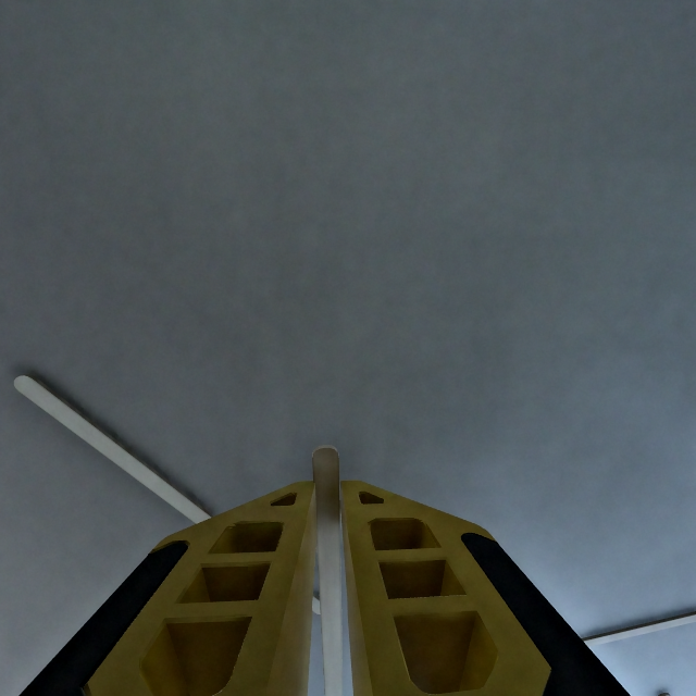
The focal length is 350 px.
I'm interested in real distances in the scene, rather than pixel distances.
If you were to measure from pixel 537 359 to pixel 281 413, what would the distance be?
0.079 m

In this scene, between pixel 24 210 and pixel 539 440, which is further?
pixel 539 440

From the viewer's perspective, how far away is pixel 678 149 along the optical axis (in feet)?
0.269

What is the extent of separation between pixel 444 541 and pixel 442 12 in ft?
0.331

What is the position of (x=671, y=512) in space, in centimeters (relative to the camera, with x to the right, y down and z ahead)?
(12.4, 6.3, 13.4)

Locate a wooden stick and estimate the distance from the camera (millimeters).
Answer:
(323, 494), 88 millimeters

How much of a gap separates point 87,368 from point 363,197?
88 millimetres

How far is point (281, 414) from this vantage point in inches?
4.22

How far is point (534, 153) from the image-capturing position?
0.266 ft

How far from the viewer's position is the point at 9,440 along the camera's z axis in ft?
0.350

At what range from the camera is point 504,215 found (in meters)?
0.086

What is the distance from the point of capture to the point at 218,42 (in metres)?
0.070

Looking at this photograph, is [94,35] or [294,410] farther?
[294,410]

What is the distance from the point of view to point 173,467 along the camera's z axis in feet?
0.373

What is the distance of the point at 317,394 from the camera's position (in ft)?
0.344

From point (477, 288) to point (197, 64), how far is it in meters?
0.081

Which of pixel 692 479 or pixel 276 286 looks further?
pixel 692 479

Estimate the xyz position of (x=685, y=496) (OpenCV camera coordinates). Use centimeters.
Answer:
(12.6, 5.5, 13.0)
